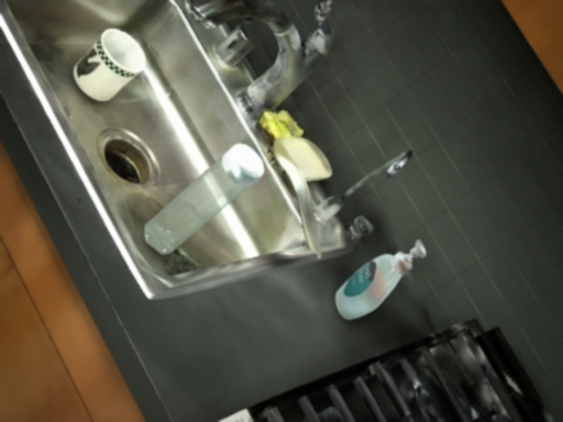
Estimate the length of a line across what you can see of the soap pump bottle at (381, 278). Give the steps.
True size ≈ 5.6 cm
Edges: (366, 263), (392, 289)
Apparent size = √((392 − 366)² + (289 − 263)²) = 37 px
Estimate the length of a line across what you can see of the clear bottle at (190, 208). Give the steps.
True size ≈ 5.6 cm
Edges: (179, 194), (204, 224)
Apparent size = √((204 − 179)² + (224 − 194)²) = 39 px
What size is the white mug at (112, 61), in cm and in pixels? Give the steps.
True size ≈ 11.3 cm
Edges: (83, 91), (134, 39)
Apparent size = √((134 − 83)² + (91 − 39)²) = 73 px
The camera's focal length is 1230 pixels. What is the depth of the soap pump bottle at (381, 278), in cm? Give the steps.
Depth = focal length × true size / apparent size = 1230 × 5.6 / 37 = 186.2 cm
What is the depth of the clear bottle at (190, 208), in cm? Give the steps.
Depth = focal length × true size / apparent size = 1230 × 5.6 / 39 = 176.6 cm
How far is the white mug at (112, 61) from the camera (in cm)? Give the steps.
Depth = focal length × true size / apparent size = 1230 × 11.3 / 73 = 190.4 cm
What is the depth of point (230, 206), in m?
1.963
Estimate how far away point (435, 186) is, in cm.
192.4
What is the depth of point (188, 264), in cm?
184.2
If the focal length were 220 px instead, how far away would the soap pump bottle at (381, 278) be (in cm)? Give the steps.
Depth = focal length × true size / apparent size = 220 × 5.6 / 37 = 33.3 cm
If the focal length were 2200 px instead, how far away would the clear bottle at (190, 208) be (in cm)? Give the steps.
Depth = focal length × true size / apparent size = 2200 × 5.6 / 39 = 315.9 cm
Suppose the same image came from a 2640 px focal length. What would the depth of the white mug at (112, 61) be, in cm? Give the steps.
Depth = focal length × true size / apparent size = 2640 × 11.3 / 73 = 408.7 cm
